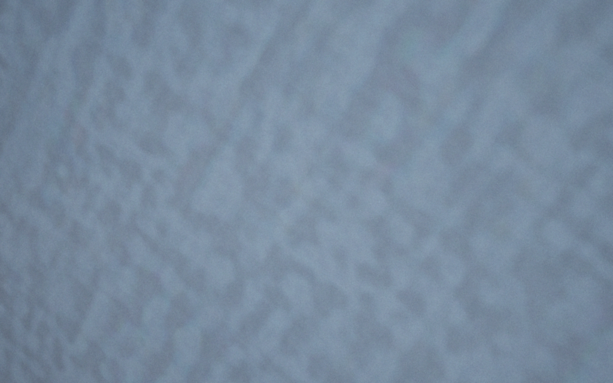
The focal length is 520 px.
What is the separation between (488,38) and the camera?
8.14 inches

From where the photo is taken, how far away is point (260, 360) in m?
0.266

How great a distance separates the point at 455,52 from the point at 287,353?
16.1cm

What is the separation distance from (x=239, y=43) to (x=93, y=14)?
0.278ft

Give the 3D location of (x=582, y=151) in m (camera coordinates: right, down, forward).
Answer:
(0.107, -0.016, 0.202)

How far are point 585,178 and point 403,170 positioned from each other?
0.070m

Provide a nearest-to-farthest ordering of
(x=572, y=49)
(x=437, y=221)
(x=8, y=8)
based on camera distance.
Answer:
(x=572, y=49)
(x=437, y=221)
(x=8, y=8)

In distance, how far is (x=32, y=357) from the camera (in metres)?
0.322

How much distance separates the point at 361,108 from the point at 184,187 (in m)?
0.100

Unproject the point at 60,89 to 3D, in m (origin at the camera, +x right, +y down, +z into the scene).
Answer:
(-0.133, -0.055, 0.282)

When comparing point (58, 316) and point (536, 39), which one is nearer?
point (536, 39)

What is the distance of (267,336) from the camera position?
262mm

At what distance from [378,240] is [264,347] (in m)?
0.084

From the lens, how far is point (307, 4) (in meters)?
0.229

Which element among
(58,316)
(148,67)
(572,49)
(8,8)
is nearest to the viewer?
(572,49)

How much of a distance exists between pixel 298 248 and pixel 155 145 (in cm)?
9.1

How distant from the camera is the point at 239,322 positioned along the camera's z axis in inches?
10.50

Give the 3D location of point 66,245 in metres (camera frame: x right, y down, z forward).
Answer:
(-0.137, 0.031, 0.298)

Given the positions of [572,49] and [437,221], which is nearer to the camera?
[572,49]

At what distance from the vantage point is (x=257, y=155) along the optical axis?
249 mm

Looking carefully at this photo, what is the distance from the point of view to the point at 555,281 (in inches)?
8.36

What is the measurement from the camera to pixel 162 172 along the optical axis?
0.880 ft

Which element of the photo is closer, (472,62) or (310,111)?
(472,62)
